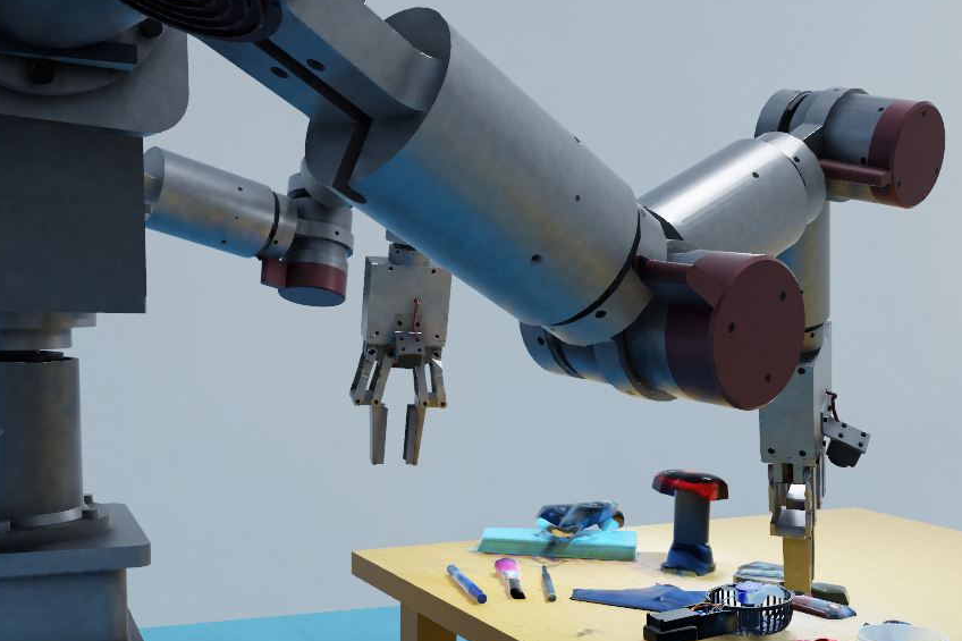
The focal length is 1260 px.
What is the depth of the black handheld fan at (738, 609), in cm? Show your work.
Real size ≈ 12.3 cm
Edges: (646, 620), (792, 604)
Apparent size = √((792 - 646)² + (620 - 604)²) = 147 px
Depth = focal length × real size / apparent size = 1260 × 12.3 / 147 = 105.4 cm
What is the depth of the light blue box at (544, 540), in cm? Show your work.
Real size ≈ 16.8 cm
Edges: (481, 537), (637, 546)
Apparent size = √((637 - 481)² + (546 - 537)²) = 156 px
Depth = focal length × real size / apparent size = 1260 × 16.8 / 156 = 135.7 cm
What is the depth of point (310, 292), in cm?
138.5
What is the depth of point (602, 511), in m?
1.342
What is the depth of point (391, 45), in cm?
46.8
